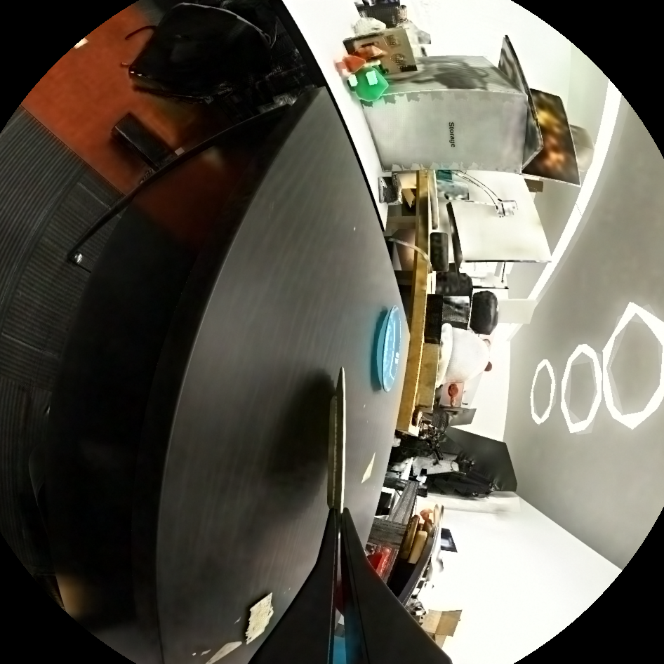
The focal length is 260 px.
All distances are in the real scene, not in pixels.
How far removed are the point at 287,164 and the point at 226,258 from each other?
5.9 centimetres

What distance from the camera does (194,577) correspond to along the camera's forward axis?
59 mm

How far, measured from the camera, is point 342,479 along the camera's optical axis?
88 millimetres

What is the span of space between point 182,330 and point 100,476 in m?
0.092

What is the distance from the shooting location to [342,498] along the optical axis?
0.086 meters

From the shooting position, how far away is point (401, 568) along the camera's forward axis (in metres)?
0.459

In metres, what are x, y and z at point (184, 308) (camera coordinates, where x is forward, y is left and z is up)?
(0.077, 0.049, 0.008)

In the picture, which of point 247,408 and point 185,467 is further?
point 247,408

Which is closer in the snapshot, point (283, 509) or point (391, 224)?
point (283, 509)

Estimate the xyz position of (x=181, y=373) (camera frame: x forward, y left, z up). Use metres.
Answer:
(0.067, 0.044, -0.012)

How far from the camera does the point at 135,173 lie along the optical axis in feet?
1.800

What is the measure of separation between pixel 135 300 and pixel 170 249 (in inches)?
1.22

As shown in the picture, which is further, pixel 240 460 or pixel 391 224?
pixel 391 224

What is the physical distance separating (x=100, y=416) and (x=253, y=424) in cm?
8.0

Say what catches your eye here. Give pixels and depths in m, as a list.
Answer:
- backpack (242, 62): 0.459 m
- cream jagged flat scrap (257, 615): 0.088 m
- blue plate (392, 336): 0.321 m
- grey box (487, 124): 0.427 m
- white round disc (336, 494): 0.093 m

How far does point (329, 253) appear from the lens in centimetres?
15.0

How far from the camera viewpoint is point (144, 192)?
0.189 metres

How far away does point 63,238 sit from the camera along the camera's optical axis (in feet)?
1.290
